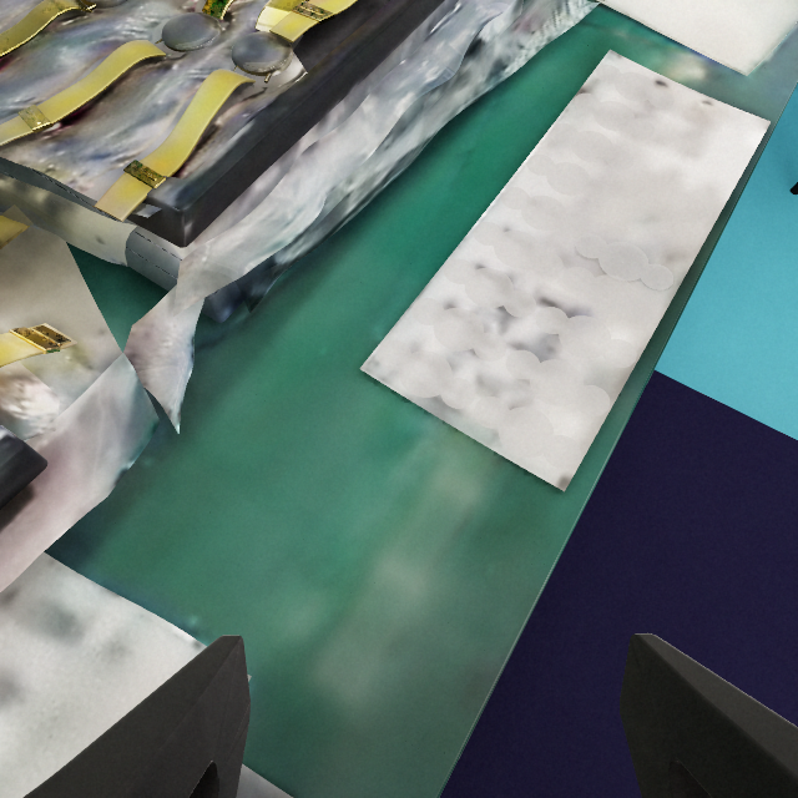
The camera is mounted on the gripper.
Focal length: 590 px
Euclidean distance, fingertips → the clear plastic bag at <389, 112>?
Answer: 40.5 cm
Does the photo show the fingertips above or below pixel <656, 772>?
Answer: above
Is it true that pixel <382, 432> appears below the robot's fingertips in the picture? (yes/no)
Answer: no
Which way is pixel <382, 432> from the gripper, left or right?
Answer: left
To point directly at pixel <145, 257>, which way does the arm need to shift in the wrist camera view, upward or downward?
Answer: up
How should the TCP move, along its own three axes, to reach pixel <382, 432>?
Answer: left by 1.7 cm, down by 9.7 cm and forward by 30.3 cm
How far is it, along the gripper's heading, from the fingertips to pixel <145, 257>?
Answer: 36.2 cm
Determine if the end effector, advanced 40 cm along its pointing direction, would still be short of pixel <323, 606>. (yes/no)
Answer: no
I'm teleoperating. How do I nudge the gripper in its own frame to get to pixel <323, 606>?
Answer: left by 5.0 cm, down by 17.4 cm and forward by 22.1 cm
